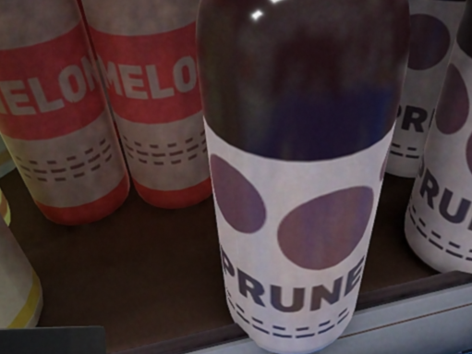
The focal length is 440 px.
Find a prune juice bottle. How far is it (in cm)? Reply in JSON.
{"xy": [281, 39], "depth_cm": 10.6}
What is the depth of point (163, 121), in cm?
23.3
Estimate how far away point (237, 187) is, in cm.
14.2
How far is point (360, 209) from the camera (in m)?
0.15
